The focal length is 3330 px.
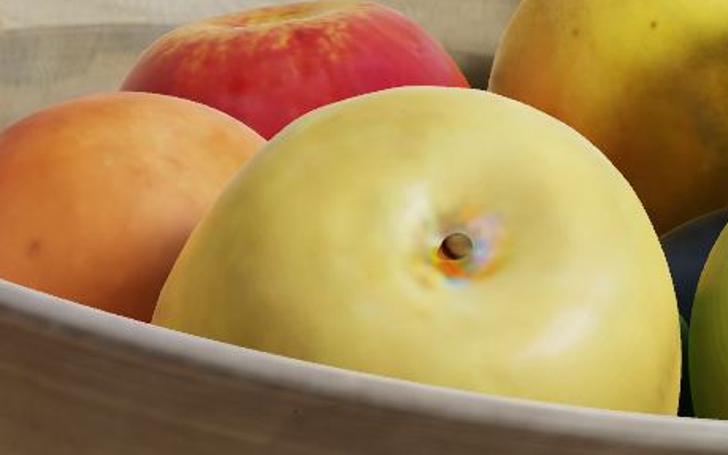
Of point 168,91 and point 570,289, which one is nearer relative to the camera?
point 570,289

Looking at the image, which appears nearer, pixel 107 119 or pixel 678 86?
pixel 107 119

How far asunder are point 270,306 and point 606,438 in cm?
6.3

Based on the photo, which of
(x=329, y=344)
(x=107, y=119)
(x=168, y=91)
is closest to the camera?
(x=329, y=344)

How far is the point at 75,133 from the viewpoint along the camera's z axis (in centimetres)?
52.4

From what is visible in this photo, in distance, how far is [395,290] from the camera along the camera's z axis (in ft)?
1.463

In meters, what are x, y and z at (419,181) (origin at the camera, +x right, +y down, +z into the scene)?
(0.008, -0.006, 0.455)

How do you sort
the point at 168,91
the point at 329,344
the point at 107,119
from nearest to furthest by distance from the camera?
the point at 329,344, the point at 107,119, the point at 168,91

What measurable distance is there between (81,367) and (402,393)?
0.042 m

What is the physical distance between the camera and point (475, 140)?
45.9cm

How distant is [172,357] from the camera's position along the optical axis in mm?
409

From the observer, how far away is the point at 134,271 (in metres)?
0.509

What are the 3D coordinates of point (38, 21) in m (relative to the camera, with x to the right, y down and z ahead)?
(-0.064, -0.040, 0.655)

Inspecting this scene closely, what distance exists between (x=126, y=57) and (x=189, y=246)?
0.197m

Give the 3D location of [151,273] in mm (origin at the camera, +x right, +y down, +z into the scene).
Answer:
(-33, 7, 510)

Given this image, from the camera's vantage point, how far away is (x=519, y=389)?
1.450 feet

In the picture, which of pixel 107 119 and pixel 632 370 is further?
pixel 107 119

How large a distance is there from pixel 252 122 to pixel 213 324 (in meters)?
0.125

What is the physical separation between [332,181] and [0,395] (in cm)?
5.7

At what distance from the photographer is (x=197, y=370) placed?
1.340ft

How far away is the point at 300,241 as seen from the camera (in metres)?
0.449

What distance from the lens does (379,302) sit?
17.50 inches
